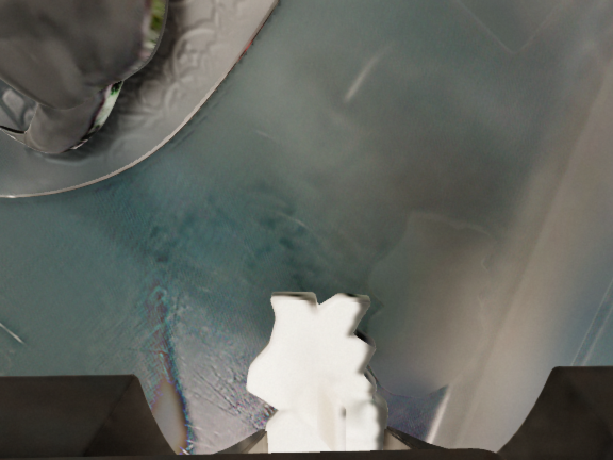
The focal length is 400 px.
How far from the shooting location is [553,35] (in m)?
0.145

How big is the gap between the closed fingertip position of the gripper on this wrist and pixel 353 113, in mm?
121

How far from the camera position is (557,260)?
172mm

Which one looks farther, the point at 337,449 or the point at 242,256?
the point at 242,256

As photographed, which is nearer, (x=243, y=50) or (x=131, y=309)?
(x=243, y=50)

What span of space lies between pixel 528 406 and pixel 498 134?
13.7cm

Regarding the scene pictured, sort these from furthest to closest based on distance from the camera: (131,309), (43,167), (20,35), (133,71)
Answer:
(131,309)
(43,167)
(133,71)
(20,35)

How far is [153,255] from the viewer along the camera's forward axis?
16.8cm

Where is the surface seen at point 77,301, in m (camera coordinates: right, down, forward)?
(-0.096, 0.030, 0.174)

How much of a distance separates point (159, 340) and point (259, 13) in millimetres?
138

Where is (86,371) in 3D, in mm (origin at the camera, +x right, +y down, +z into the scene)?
(-98, 63, 184)

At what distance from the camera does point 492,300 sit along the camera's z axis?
178 mm

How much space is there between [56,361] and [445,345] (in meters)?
0.174

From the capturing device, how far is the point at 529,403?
195mm

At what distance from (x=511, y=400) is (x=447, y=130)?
5.43 inches

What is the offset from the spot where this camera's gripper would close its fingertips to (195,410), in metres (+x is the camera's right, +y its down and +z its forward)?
(-0.058, 0.009, 0.046)

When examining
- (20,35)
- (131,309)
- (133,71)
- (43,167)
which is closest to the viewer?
(20,35)

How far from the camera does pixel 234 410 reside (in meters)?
0.193

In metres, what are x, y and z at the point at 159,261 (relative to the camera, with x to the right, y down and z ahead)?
(-0.060, 0.013, 0.169)

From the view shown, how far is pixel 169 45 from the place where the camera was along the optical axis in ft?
0.466

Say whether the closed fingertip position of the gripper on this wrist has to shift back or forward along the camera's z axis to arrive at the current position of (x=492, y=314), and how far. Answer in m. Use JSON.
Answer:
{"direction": "forward", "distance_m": 0.033}

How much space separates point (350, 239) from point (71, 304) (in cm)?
12.0

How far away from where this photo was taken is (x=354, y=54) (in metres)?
0.146

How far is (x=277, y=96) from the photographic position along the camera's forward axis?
150 millimetres

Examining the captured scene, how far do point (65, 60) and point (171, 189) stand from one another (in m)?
0.056

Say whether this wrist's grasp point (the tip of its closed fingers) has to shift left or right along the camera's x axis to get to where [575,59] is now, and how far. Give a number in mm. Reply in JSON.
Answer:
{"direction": "right", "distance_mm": 95}

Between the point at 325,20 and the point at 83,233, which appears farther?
the point at 83,233
